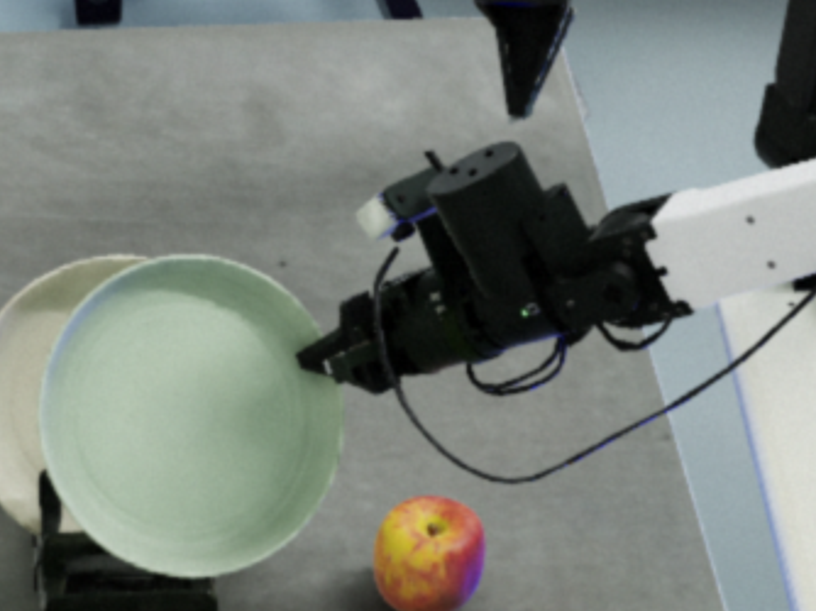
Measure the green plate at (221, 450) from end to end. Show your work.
Physical span ≈ 19.7 cm
Endpoints: (190, 254), (190, 576)
Span in pixels = 576 - 254 = 322 px
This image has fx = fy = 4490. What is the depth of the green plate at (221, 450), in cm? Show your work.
Distance = focal length · physical span / span in pixels = 4490 · 19.7 / 322 = 274.7 cm
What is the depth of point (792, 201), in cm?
252.7
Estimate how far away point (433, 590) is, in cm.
282.8
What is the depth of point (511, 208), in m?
2.618
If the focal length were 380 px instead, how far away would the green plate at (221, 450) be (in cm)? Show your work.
Distance = focal length · physical span / span in pixels = 380 · 19.7 / 322 = 23.2 cm
